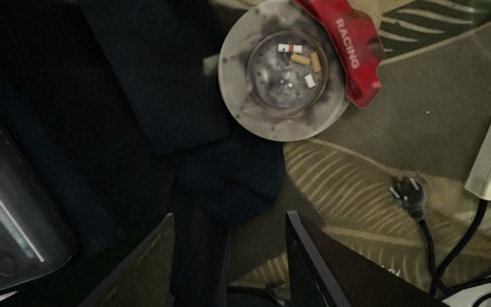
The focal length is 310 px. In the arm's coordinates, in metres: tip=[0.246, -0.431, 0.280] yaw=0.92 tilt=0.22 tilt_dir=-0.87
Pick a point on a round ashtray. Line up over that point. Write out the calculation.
Round ashtray: pixel (354, 55)
Where the gripper would land: (250, 119)
Error right in the picture ≈ 0.098 m
Error up in the picture ≈ 0.065 m
Picture right, in the arm's axes = (cos(yaw), sin(yaw)) = (cos(0.92), sin(0.92)) = (0.606, 0.796)
Picture up, in the arm's axes = (-sin(yaw), cos(yaw)) = (-0.796, 0.606)
Move = error right × picture right + error up × picture up = 0.098 × (0.606, 0.796) + 0.065 × (-0.796, 0.606) = (0.008, 0.117) m
Goal = tip + move = (0.246, -0.431) + (0.008, 0.117) = (0.254, -0.314) m
Distance to move = √(0.008² + 0.117²) = 0.117 m
Lined up before moving (within 0.02 m)? 0.117 ≥ 0.02, so no
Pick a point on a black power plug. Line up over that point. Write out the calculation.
Black power plug: pixel (407, 193)
Where the gripper would land: (250, 119)
Error right in the picture ≈ 0.188 m
Error up in the picture ≈ -0.093 m
Picture right, in the arm's axes = (cos(yaw), sin(yaw)) = (cos(0.92), sin(0.92)) = (0.606, 0.796)
Picture up, in the arm's axes = (-sin(yaw), cos(yaw)) = (-0.796, 0.606)
Move = error right × picture right + error up × picture up = 0.188 × (0.606, 0.796) + (-0.093) × (-0.796, 0.606) = (0.188, 0.093) m
Goal = tip + move = (0.246, -0.431) + (0.188, 0.093) = (0.434, -0.338) m
Distance to move = √(0.188² + 0.093²) = 0.210 m
Lined up before moving (within 0.02 m)? 0.210 ≥ 0.02, so no
